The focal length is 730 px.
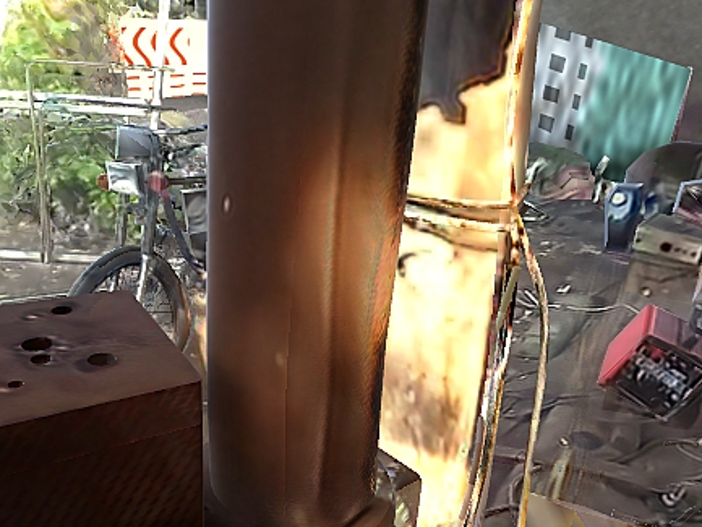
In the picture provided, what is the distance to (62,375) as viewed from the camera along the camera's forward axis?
0.197 m

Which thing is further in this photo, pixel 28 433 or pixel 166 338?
pixel 166 338

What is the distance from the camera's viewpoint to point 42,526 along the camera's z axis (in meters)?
0.187

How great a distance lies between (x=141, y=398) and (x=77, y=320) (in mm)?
51

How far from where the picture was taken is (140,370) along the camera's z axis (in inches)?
8.03

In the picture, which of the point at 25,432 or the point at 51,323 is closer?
the point at 25,432

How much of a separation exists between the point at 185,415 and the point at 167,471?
0.017 metres

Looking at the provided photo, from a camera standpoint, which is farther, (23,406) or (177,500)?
(177,500)

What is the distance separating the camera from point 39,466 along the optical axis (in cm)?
18.2

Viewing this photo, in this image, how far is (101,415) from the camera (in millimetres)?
187

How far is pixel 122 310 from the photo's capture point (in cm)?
23.9

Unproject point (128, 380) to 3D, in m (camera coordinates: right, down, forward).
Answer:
(-0.061, 0.032, 0.198)

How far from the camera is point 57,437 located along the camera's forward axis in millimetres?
182

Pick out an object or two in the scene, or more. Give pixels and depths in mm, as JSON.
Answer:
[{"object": "brown block", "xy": [52, 388], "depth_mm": 191}]

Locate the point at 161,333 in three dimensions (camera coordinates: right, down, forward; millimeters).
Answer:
(-59, 22, 227)

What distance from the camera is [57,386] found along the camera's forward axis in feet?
0.629

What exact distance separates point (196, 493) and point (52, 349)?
60 millimetres

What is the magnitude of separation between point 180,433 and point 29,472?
0.132 ft
